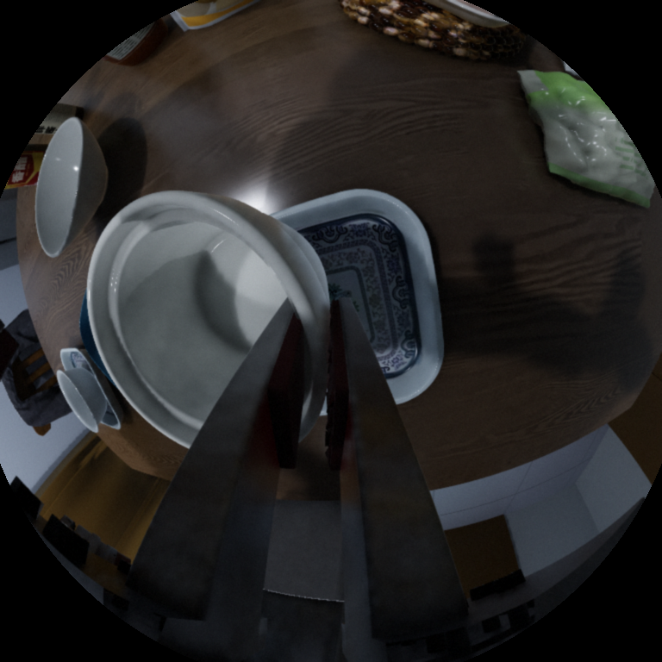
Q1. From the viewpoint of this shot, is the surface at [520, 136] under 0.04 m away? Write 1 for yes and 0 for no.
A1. 0

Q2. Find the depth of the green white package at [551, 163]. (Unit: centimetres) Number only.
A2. 9.7

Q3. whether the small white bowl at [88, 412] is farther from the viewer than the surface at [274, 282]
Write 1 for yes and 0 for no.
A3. 1

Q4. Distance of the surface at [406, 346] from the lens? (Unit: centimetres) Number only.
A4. 17.6

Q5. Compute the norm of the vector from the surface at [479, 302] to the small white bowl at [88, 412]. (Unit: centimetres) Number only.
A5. 56.8

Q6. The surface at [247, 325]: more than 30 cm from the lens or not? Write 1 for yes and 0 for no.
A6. 0

